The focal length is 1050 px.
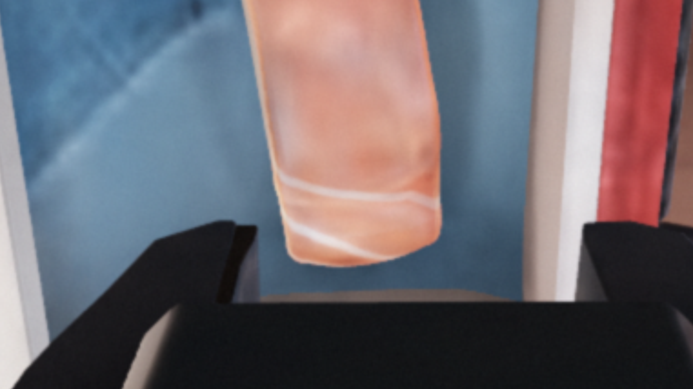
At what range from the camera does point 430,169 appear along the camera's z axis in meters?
0.180

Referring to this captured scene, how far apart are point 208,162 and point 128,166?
15 mm

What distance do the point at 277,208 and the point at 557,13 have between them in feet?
0.235

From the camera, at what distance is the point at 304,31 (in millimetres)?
167

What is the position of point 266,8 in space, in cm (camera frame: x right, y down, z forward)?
(-1.3, -3.0, 16.8)

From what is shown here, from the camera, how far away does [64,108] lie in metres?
0.181

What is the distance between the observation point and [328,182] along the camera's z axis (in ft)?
0.576

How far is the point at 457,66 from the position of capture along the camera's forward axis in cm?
19.4

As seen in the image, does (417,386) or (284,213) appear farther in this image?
(284,213)

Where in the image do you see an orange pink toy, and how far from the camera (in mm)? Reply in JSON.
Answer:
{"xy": [321, 146], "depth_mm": 171}

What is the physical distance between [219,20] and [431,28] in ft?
0.125

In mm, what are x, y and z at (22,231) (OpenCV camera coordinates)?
(-45, 5, 149)

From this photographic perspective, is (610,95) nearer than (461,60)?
Yes

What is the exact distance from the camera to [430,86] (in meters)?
0.173

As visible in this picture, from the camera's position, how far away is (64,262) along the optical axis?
189mm

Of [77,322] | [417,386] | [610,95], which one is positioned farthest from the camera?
[610,95]

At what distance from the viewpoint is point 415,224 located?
0.617ft
